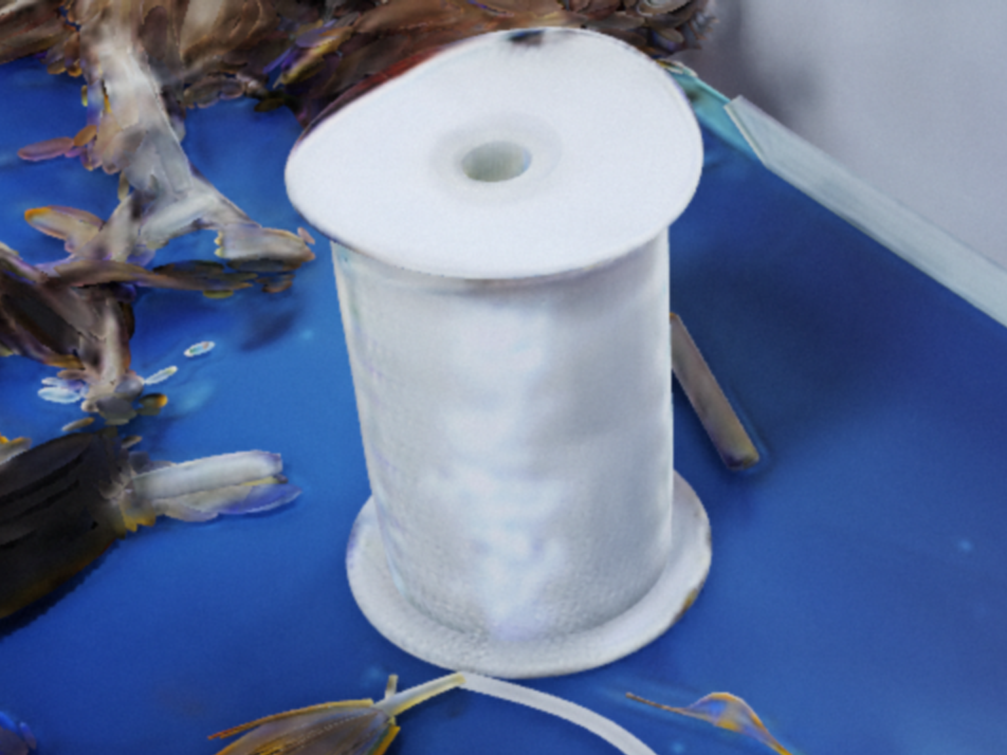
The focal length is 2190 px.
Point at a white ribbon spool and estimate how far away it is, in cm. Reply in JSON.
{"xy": [467, 300], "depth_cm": 47.2}
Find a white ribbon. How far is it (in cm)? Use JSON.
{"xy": [611, 729], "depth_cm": 51.2}
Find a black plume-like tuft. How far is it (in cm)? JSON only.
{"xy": [44, 547], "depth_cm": 57.0}
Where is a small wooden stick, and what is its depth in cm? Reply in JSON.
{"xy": [706, 397], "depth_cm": 60.3}
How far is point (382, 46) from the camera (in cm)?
69.1
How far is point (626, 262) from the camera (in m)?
0.48
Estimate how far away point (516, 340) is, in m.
0.48
